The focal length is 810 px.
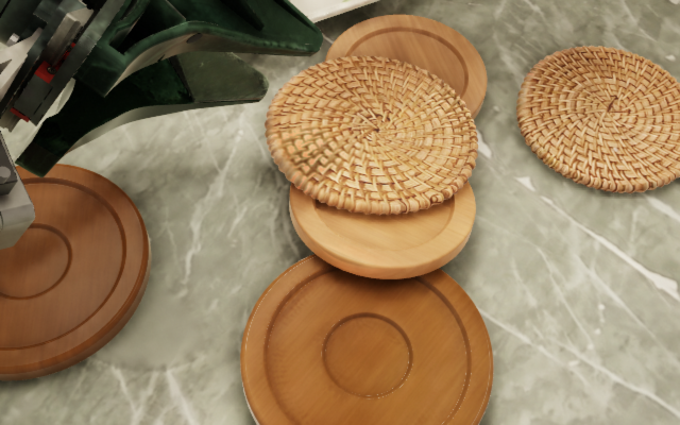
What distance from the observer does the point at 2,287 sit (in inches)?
14.51

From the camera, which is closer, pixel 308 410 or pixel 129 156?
pixel 308 410

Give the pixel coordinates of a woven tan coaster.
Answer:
(426, 136)

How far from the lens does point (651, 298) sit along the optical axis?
0.39 m

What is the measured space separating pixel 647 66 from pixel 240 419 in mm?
300

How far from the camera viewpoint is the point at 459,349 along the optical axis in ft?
1.17

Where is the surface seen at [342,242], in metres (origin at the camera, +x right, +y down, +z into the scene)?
(0.001, 0.014, 0.371)

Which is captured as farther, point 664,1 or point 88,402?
point 664,1

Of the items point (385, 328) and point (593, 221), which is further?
point (593, 221)

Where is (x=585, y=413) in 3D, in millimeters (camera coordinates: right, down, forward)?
(108, 89, 355)

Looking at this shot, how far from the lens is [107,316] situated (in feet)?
1.18

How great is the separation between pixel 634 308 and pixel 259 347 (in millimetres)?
179

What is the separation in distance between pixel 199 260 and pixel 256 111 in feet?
0.32

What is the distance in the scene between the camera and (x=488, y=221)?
1.338ft

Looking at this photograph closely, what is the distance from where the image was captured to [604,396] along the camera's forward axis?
0.36 meters

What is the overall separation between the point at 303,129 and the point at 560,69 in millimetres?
156

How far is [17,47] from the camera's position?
0.28 meters

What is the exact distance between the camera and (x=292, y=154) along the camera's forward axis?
1.304ft
